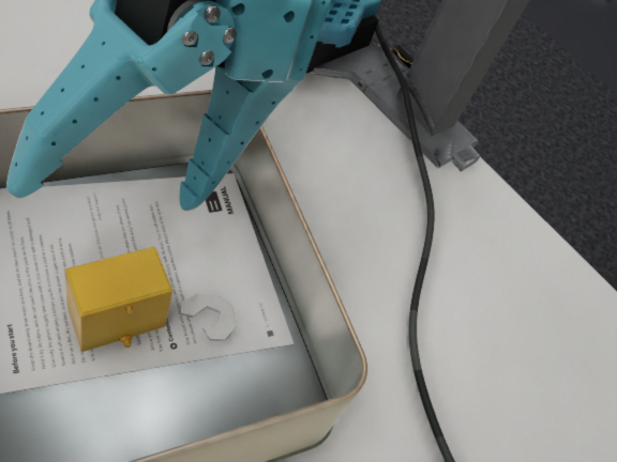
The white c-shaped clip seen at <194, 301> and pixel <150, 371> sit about 4.1 cm from each other.
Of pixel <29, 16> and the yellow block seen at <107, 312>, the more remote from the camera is pixel <29, 16>.
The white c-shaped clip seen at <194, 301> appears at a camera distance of 35.4 cm.
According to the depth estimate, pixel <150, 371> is 33.3 cm from the camera.
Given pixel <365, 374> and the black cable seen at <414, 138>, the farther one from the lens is the black cable seen at <414, 138>.
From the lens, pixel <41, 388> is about 31.7 cm away.
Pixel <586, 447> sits 36.9 cm from the camera.
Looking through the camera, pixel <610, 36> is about 195.6 cm away.
